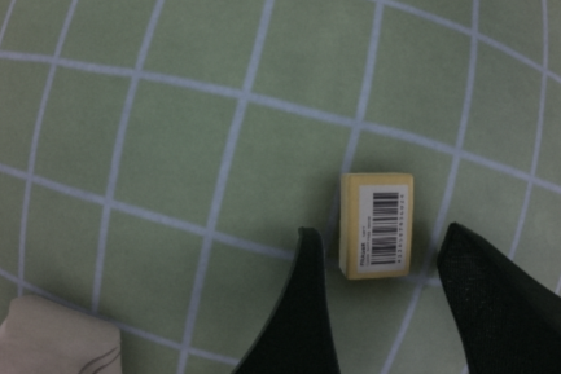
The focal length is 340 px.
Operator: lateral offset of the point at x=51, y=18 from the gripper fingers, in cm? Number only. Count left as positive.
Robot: +13.1
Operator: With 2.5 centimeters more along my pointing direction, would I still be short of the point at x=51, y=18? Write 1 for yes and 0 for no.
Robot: 1
